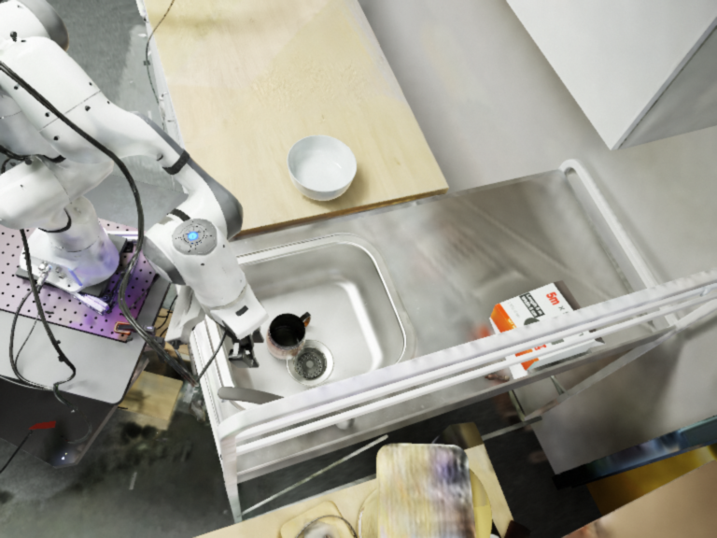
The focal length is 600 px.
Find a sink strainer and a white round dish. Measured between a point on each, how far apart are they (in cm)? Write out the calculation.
Sink strainer: at (314, 365), depth ≈ 152.6 cm
White round dish: at (323, 161), depth ≈ 159.0 cm
Offset in the image plane ≈ 53.1 cm
Depth offset = 159.0 - 152.6 = 6.4 cm
Total distance = √(offset in the image plane² + depth offset²) = √(53.1² + 6.4²) = 53.5 cm
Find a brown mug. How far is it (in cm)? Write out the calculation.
Position in the image: (284, 331)
Edges: (280, 359), (291, 313)
Span in the image = √((291 - 280)² + (359 - 313)²) = 47 px
True span ≈ 11.6 cm
Depth = focal length · true span / span in the image = 600 · 11.6 / 47 = 148.1 cm
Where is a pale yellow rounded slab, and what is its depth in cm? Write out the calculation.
Position in the image: (297, 522)
Edges: (281, 530), (337, 508)
Span in the image = √((337 - 281)² + (530 - 508)²) = 60 px
True span ≈ 11.7 cm
Depth = focal length · true span / span in the image = 600 · 11.7 / 60 = 117.0 cm
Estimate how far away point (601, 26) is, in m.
1.087
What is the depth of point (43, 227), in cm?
120.9
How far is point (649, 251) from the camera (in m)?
1.540
